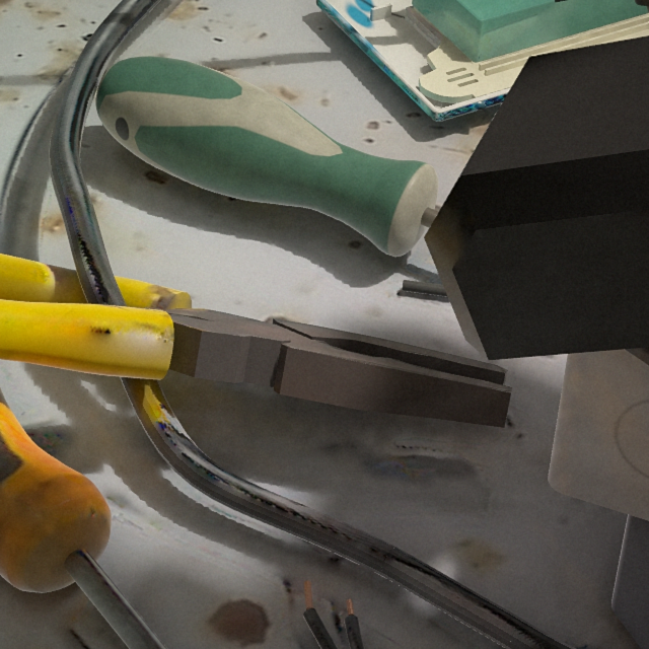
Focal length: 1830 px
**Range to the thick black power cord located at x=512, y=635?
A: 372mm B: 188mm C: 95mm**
A

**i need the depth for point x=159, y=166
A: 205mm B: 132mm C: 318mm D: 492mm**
D

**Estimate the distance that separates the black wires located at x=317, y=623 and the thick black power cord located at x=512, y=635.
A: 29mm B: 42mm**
B

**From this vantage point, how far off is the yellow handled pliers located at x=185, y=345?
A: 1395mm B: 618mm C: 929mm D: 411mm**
D

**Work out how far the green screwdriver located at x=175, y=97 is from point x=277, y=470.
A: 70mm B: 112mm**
B

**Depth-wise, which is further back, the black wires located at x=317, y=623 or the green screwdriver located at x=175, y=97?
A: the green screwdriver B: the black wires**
A

